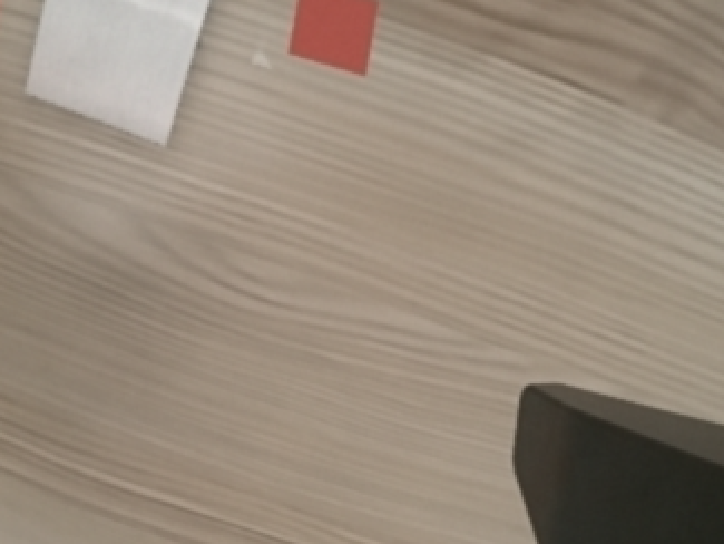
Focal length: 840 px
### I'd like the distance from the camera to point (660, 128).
about 20.7 centimeters

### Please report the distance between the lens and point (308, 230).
about 22.8 centimeters

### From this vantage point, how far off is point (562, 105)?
about 20.6 centimeters

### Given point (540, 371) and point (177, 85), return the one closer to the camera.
point (177, 85)

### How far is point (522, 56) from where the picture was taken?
about 20.2 centimeters

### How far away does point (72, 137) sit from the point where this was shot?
about 22.1 centimeters

